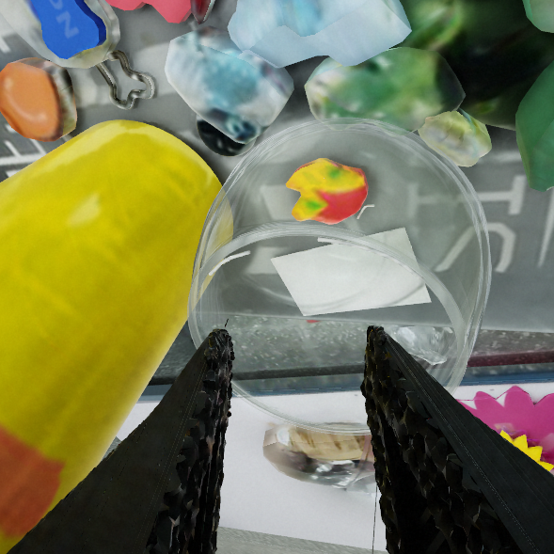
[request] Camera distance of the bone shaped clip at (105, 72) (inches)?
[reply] 5.8 inches
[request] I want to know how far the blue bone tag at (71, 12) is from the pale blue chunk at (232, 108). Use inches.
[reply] 2.7 inches
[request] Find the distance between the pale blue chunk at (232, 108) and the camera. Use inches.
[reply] 4.6 inches
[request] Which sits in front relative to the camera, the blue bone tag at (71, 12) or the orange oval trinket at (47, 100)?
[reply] the blue bone tag
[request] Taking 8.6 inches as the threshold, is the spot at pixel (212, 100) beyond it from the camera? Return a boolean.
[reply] false
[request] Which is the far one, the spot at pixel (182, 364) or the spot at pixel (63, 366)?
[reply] the spot at pixel (182, 364)
